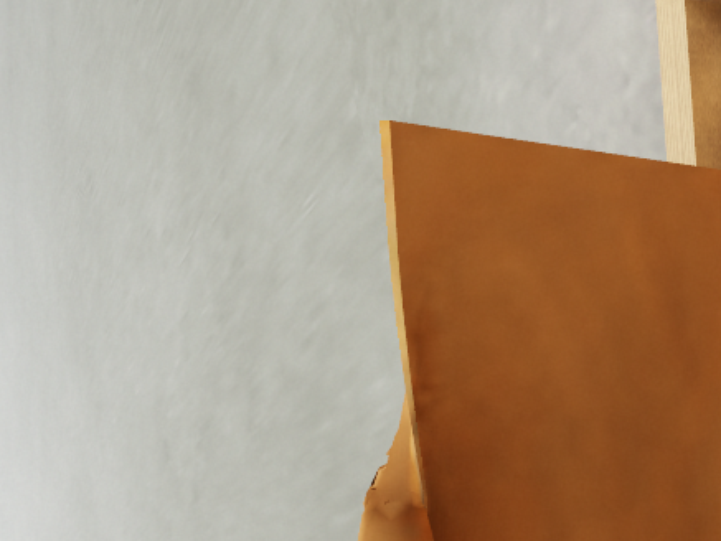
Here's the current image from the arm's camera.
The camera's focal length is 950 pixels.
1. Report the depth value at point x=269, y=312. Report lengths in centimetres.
Maybe 46.3 centimetres.
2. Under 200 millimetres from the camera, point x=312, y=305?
no
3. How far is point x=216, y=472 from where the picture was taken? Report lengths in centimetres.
It's roughly 54.3 centimetres from the lens.
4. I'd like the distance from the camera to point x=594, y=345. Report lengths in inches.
Close to 4.3 inches.
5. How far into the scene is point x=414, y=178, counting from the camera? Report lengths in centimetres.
Depth: 9.2 centimetres.
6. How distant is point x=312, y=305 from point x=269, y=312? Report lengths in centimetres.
About 4.9 centimetres, straight-line.
